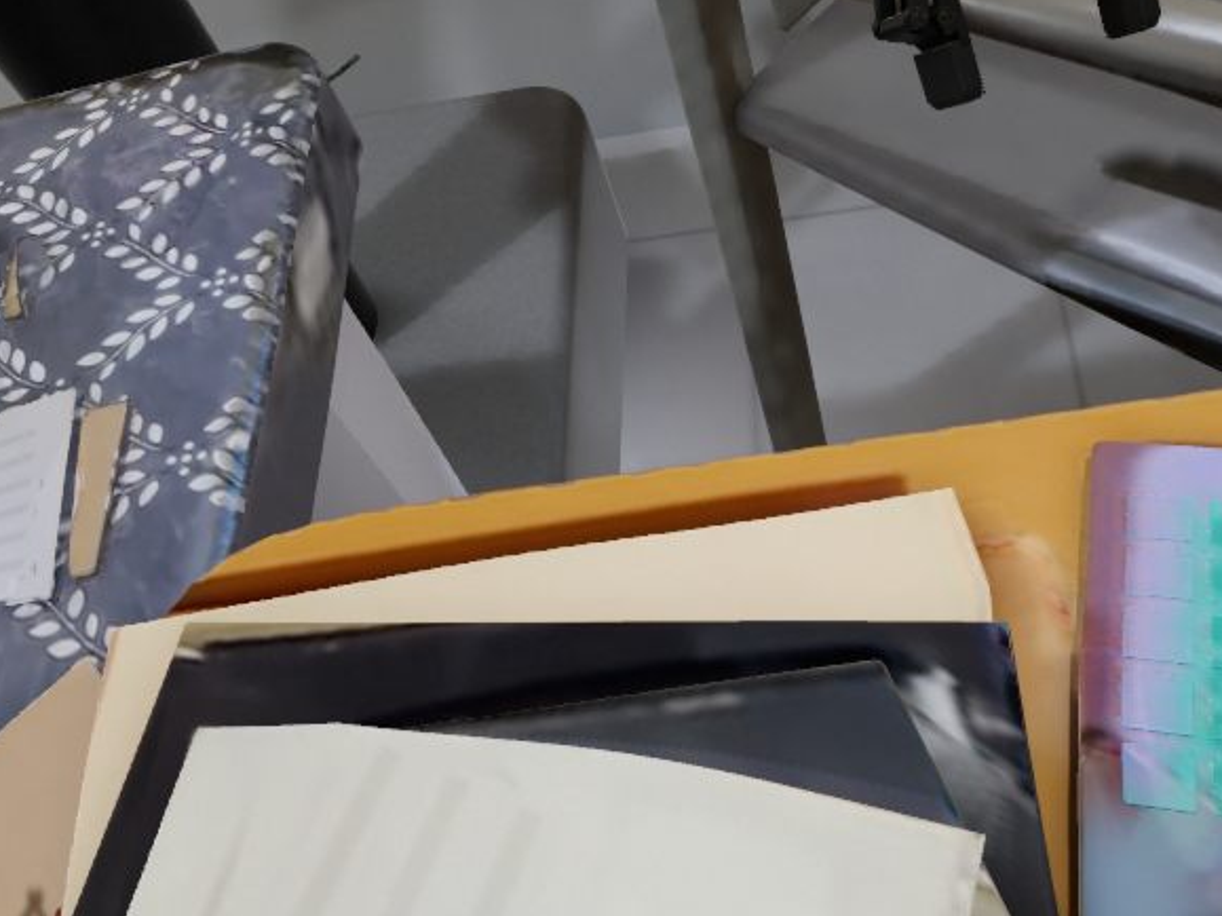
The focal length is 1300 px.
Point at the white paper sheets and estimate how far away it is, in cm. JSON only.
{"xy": [830, 914], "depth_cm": 22.4}
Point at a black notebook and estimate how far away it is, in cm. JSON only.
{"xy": [822, 741], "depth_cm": 24.4}
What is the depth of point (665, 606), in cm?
31.1
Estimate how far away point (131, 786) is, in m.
0.304
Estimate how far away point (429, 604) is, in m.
0.329
